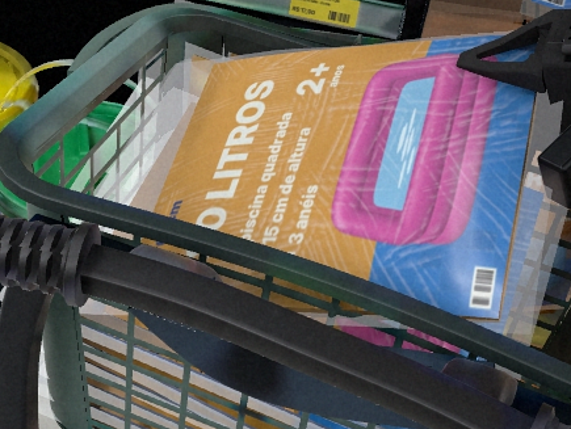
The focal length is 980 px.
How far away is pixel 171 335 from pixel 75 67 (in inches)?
9.16

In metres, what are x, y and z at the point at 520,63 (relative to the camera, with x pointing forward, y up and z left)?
(0.675, 0.104, -0.162)

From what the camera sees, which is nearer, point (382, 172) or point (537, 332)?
point (382, 172)

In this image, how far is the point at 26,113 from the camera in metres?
0.681

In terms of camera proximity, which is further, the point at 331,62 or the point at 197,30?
the point at 197,30

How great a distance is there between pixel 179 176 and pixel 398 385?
354 mm

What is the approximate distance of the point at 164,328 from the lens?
2.129 ft

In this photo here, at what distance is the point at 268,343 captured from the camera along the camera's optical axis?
0.477 m

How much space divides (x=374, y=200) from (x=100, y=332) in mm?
244

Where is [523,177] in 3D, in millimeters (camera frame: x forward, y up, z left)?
(649, 24, -157)

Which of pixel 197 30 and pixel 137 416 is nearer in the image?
pixel 137 416

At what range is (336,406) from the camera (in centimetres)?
63.7

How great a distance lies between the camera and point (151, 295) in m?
0.487

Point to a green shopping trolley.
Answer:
[276,391]

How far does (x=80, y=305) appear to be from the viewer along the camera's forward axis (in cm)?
50.2

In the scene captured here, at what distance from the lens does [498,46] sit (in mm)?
708

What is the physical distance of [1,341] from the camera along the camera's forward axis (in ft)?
2.350

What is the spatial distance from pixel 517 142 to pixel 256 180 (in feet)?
0.624
